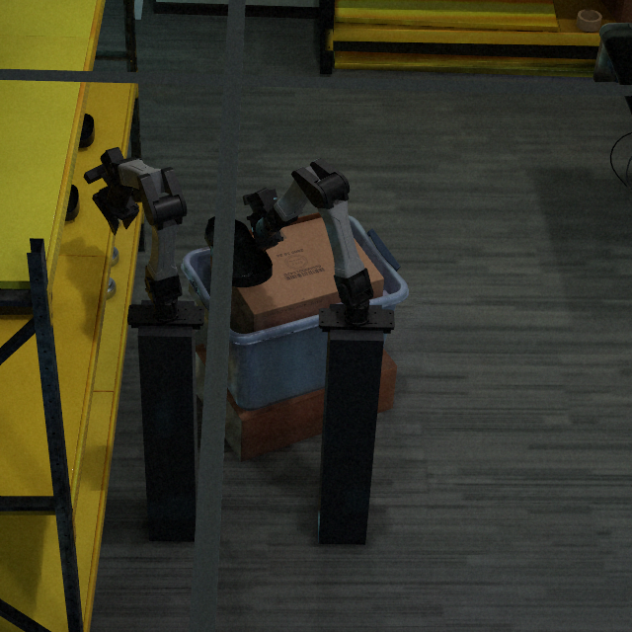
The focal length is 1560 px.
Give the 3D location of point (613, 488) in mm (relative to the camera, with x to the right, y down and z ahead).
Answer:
(922, 533, 4818)

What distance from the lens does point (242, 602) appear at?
4.443 meters

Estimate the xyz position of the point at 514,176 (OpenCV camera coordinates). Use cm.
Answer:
(76.5, -53.7, 598.6)

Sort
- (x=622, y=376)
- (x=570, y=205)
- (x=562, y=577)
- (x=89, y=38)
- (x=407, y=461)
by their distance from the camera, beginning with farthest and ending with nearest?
(x=570, y=205) → (x=622, y=376) → (x=407, y=461) → (x=562, y=577) → (x=89, y=38)

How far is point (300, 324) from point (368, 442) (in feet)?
1.423

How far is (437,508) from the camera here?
4.732 m

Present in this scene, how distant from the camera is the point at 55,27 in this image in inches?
154.37

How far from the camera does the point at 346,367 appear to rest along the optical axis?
4.121 m

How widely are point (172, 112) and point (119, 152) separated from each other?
2186mm

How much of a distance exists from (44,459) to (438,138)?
282.2 centimetres

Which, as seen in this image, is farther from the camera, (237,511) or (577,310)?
(577,310)

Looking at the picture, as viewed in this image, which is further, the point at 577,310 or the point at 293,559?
the point at 577,310

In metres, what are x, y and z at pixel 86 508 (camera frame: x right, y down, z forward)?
(-0.647, 0.541, 4.384)

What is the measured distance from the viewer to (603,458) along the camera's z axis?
4909 mm

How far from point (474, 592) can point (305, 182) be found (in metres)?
1.366

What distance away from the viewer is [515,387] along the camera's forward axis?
5130 millimetres

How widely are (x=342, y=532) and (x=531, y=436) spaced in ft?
2.521

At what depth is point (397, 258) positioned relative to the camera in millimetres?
5598

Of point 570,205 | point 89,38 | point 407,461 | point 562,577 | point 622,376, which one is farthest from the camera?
point 570,205

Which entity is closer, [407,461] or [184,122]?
[407,461]

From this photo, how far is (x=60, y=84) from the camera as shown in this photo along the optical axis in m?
3.731

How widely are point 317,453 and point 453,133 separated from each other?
71.67 inches

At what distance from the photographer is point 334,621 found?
4.406 m
